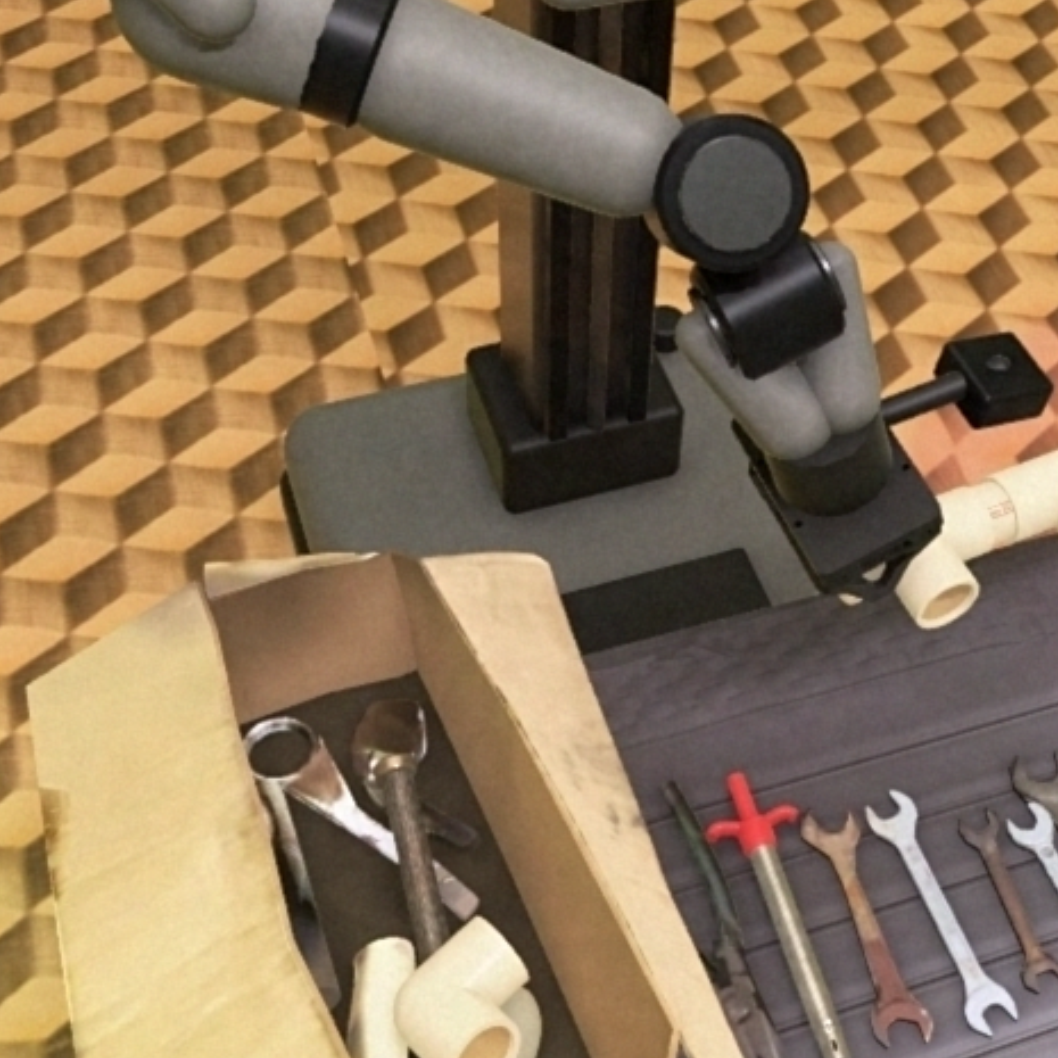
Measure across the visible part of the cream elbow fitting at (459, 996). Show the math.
Physical span ≈ 5.9 cm
Edges: (425, 962), (516, 1053)
Apparent span = sqrt((516 - 425)^2 + (1053 - 962)^2) = 129 px
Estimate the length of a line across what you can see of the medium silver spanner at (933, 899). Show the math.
Physical span ≈ 12.2 cm
Edges: (892, 817), (987, 1007)
Apparent span = sqrt((987 - 892)^2 + (1007 - 817)^2) = 212 px
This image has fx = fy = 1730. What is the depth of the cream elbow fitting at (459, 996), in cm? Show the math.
Depth = focal length * physical span / apparent span = 1730 * 5.9 / 129 = 79.1 cm
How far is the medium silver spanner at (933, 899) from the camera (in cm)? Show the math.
Depth = focal length * physical span / apparent span = 1730 * 12.2 / 212 = 99.6 cm
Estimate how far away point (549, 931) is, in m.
0.853
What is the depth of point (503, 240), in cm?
135.8
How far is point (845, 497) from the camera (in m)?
0.791
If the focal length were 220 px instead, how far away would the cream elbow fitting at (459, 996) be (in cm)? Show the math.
Depth = focal length * physical span / apparent span = 220 * 5.9 / 129 = 10.1 cm
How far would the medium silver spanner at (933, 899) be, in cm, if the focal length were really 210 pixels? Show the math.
Depth = focal length * physical span / apparent span = 210 * 12.2 / 212 = 12.1 cm
